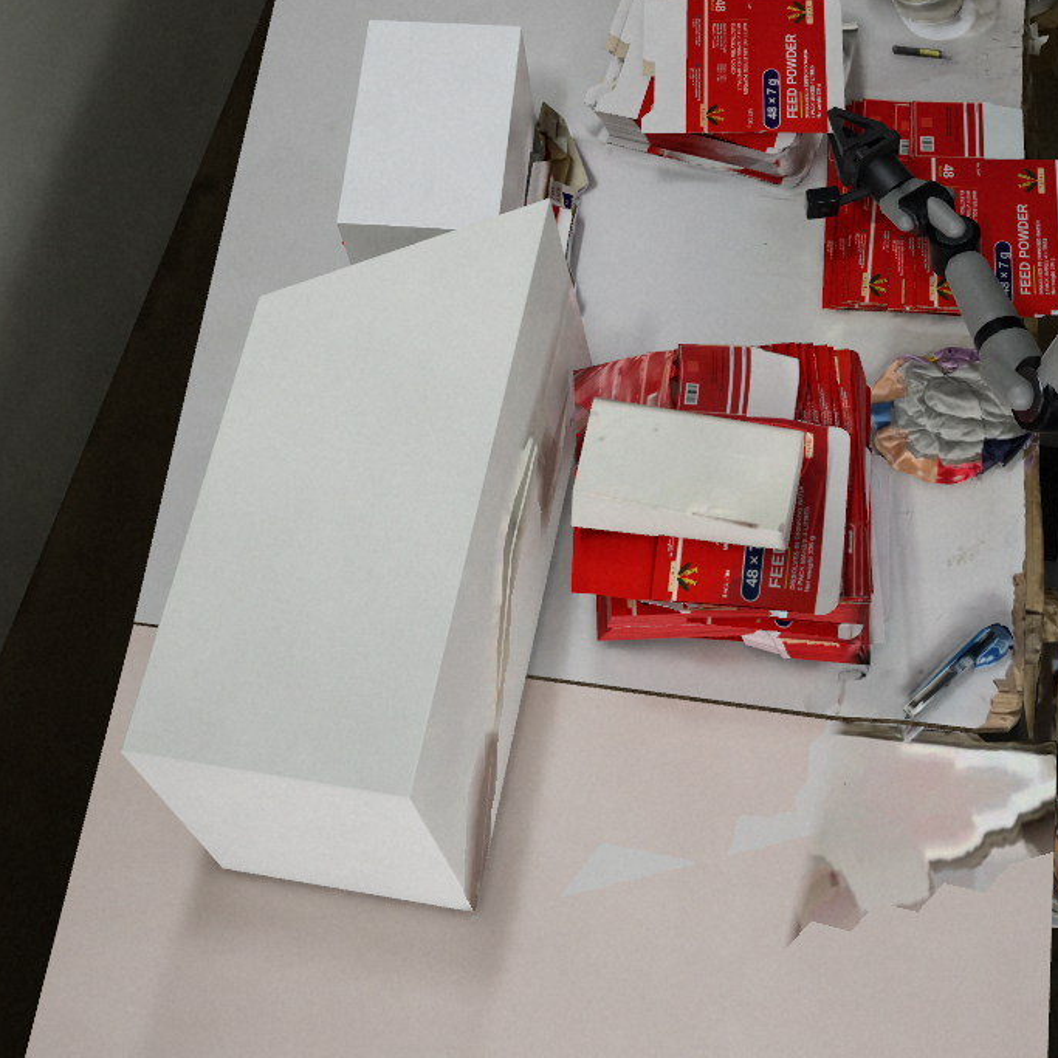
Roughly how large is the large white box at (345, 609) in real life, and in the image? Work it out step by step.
Real span ≈ 73.5 cm
Edges: (287, 879), (425, 240)
Span in the image = √((425 - 287)² + (879 - 240)²) = 654 px
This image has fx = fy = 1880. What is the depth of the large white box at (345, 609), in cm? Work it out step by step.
Depth = focal length × real span / span in the image = 1880 × 73.5 / 654 = 211.3 cm
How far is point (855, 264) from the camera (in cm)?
244.7
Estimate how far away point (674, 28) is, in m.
2.539
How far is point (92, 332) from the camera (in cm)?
333.6
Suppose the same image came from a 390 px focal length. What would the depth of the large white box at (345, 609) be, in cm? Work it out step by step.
Depth = focal length × real span / span in the image = 390 × 73.5 / 654 = 43.8 cm
